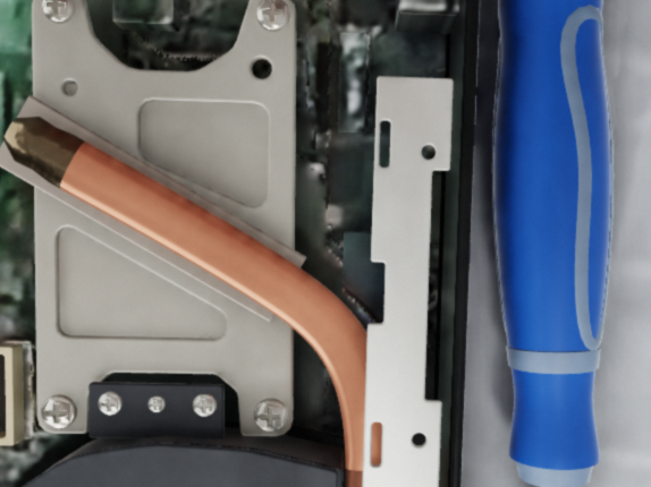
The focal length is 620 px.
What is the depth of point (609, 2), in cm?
12.5
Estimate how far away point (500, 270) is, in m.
0.115
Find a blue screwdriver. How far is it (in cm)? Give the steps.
Location: (573, 265)
Endpoints: (500, 301), (606, 301)
Size in the image = 606 − 500 = 106 px
Physical size ≈ 1.9 cm
Depth = focal length × physical size / size in the image = 620 × 1.9 / 106 = 11.1 cm
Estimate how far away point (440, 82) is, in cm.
10.2
